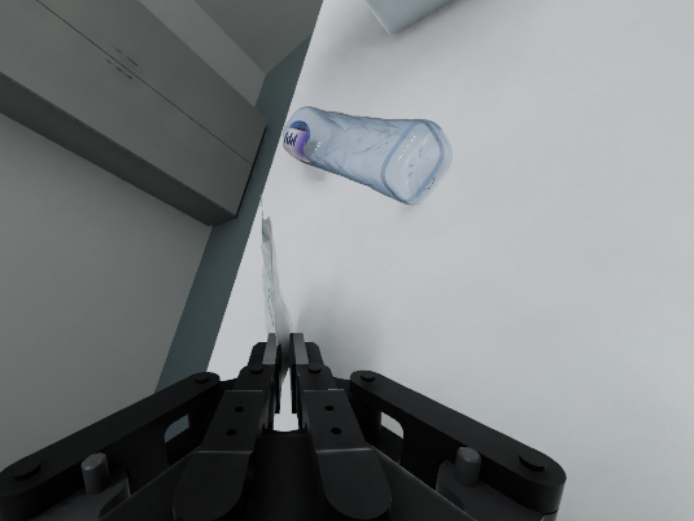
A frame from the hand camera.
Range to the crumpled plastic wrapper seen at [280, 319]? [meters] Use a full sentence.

The range from the camera to the crumpled plastic wrapper seen at [280, 319] is 0.136 metres.

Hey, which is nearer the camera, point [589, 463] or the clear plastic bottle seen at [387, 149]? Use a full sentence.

Between point [589, 463] and the clear plastic bottle seen at [387, 149], the one more in the foreground is point [589, 463].

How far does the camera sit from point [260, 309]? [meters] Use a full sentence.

The camera's distance to point [260, 309] comes out to 0.353 metres.

